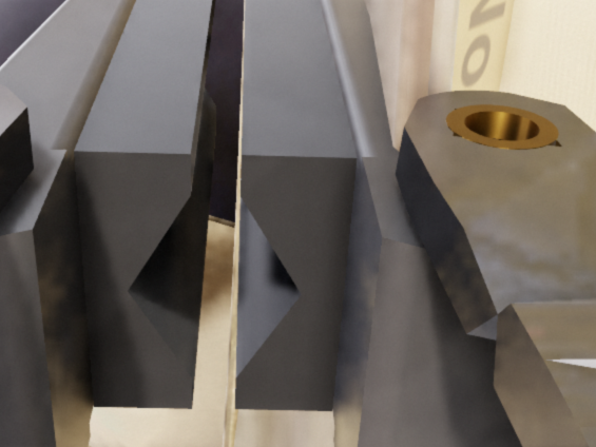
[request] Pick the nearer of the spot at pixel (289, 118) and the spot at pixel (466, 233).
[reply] the spot at pixel (466, 233)
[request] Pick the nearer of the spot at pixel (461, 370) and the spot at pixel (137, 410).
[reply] the spot at pixel (461, 370)
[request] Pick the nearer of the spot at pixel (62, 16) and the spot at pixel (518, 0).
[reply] the spot at pixel (62, 16)
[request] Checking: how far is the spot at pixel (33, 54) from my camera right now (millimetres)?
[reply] around 69 mm
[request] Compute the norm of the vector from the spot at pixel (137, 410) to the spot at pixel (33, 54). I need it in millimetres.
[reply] around 248 mm
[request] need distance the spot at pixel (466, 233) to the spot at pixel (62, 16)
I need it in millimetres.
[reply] around 52 mm
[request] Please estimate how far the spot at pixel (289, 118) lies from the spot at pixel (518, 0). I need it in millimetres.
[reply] around 271 mm
